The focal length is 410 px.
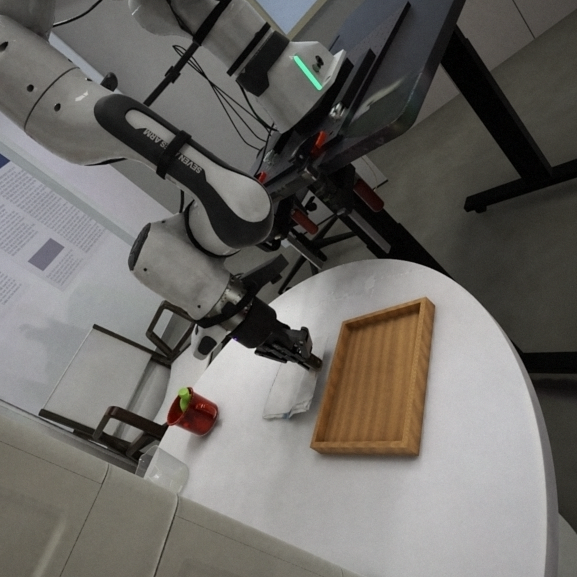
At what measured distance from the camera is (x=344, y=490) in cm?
55.7

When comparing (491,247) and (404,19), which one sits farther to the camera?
(491,247)

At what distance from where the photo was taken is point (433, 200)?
2172 millimetres

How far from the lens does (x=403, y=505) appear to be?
0.485 meters

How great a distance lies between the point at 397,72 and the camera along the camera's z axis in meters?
0.718

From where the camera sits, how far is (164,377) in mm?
2005

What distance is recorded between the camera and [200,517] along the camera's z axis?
1.105 ft

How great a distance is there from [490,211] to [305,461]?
155.9 cm

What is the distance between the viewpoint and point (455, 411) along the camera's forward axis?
50.7cm

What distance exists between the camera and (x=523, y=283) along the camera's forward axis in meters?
1.464

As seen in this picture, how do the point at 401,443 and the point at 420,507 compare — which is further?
the point at 401,443

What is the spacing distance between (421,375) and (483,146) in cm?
195.8

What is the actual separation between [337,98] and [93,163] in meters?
0.461

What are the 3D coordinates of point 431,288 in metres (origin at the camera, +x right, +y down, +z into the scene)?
(0.229, 0.001, 0.665)

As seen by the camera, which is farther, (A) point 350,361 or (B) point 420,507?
(A) point 350,361

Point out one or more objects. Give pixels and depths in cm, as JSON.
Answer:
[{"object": "red mug", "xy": [198, 425], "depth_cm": 89.2}, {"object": "white folded towel", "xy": [280, 404], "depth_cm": 76.7}, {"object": "wooden tray", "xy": [341, 346], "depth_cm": 71.5}]

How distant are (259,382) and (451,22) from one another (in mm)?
758

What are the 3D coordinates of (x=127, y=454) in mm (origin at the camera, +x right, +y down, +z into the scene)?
(-639, 660, 1624)
